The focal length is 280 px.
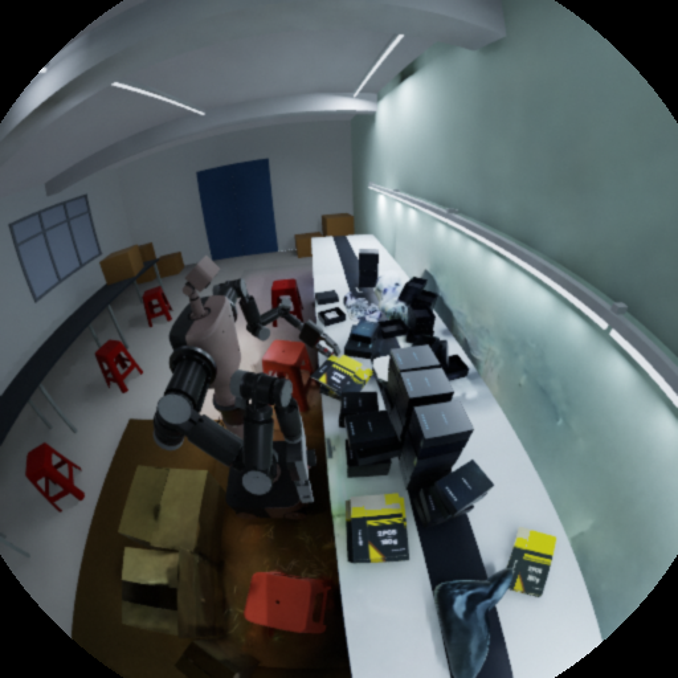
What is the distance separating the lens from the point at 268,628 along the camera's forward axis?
2.925ft

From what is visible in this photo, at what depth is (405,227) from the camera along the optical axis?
97.19 inches

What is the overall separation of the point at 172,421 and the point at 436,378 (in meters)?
0.846

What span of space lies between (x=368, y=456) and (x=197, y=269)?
850mm

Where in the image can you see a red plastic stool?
(291,589)

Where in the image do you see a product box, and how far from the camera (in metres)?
(421, 360), 1.031 metres

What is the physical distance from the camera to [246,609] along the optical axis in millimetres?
720

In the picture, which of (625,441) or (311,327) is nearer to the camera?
(625,441)

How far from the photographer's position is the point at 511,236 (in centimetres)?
103.3

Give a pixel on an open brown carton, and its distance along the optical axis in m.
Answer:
(179,596), 0.687 m

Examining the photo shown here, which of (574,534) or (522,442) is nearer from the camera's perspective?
(574,534)

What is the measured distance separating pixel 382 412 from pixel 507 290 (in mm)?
823

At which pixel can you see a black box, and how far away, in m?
(428, 501), 0.818 m

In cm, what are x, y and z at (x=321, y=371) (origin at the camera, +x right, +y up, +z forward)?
(-9.6, -17.4, 147.3)

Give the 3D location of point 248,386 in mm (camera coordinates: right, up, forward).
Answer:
(-183, -95, 533)

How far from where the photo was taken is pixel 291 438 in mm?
602

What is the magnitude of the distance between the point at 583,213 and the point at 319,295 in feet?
6.150

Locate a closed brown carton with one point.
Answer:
(162,506)

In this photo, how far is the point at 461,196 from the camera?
1.393 metres

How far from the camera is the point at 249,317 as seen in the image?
1328mm

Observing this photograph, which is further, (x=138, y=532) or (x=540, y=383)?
(x=138, y=532)

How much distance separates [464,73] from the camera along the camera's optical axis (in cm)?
92.6
